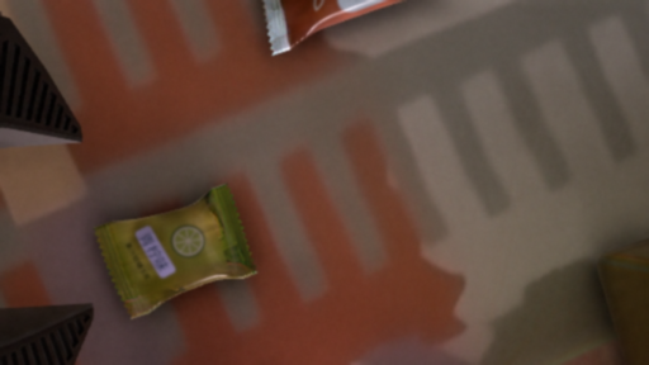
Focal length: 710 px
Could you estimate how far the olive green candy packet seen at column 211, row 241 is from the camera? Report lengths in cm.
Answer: 23.1 centimeters or so.
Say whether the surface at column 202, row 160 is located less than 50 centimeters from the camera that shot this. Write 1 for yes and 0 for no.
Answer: 1
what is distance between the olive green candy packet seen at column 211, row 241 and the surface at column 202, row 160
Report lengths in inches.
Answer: Looks like 1.1 inches.
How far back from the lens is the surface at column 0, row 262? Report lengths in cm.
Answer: About 23.6 centimeters.
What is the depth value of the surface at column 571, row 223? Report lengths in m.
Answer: Its depth is about 0.249 meters.
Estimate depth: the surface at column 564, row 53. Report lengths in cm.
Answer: Looks like 25.1 centimeters.
